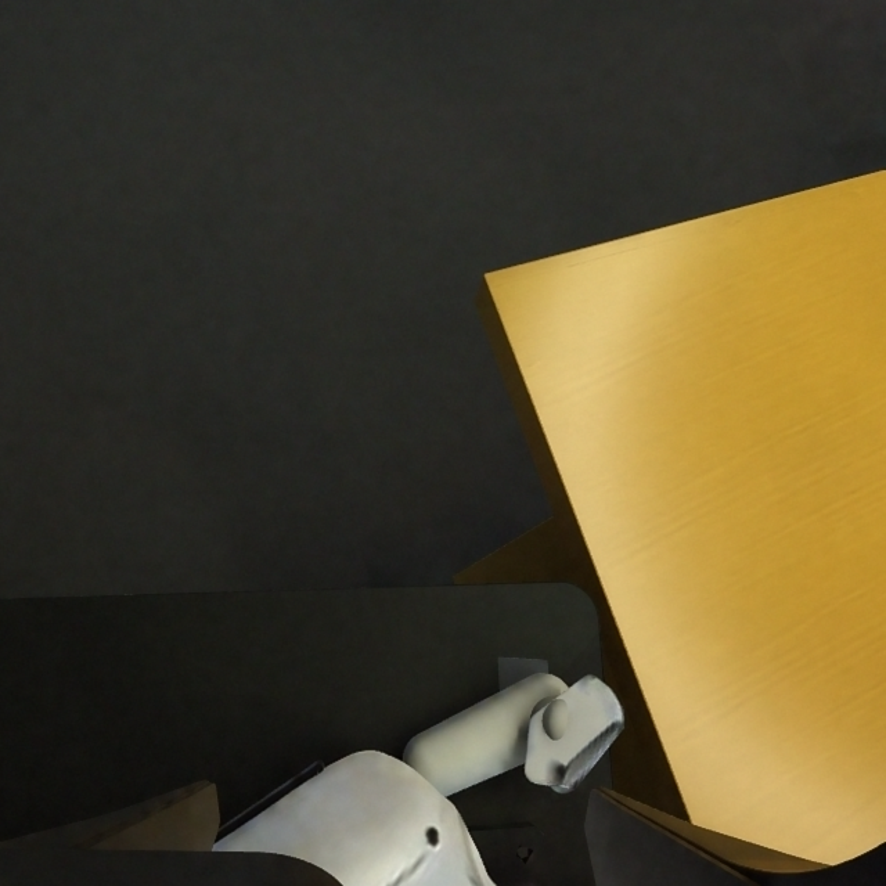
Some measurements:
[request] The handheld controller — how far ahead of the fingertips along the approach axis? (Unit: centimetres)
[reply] 16.8cm
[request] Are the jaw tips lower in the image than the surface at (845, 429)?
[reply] yes
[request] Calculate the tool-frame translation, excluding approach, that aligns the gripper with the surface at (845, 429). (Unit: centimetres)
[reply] 26.9cm to the right / 6.7cm down
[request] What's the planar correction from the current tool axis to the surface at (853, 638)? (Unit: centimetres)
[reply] 25.4cm to the right / 16.4cm down
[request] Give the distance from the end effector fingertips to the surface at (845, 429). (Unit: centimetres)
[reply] 42.7cm
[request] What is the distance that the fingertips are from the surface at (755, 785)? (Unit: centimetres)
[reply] 34.1cm
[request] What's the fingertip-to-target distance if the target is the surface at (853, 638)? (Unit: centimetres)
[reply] 38.7cm
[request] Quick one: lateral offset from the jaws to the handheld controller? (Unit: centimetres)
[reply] 3.8cm to the right
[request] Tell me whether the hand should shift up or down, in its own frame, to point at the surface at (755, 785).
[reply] down
